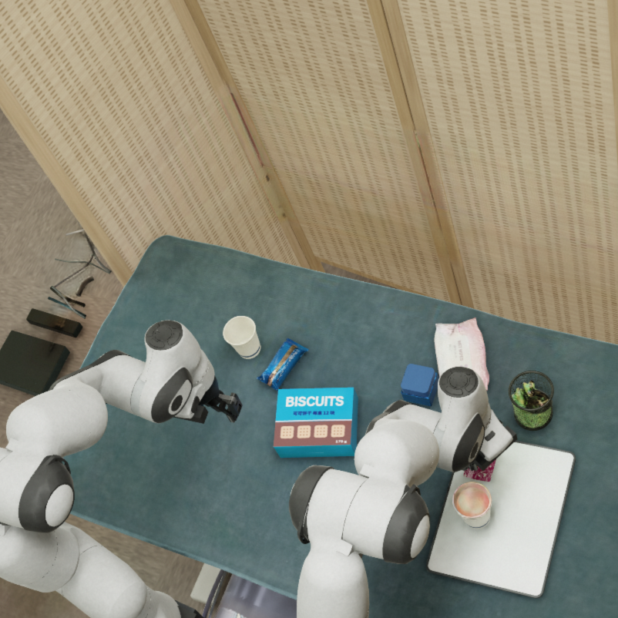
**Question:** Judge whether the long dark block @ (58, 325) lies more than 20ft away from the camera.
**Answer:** No

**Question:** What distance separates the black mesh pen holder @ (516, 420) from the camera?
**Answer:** 8.3ft

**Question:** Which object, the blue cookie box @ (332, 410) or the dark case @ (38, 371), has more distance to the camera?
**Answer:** The dark case

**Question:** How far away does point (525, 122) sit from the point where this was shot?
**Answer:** 8.4ft

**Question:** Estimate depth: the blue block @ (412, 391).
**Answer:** 8.4ft

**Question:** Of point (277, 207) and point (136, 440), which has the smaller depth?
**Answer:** Point (136, 440)

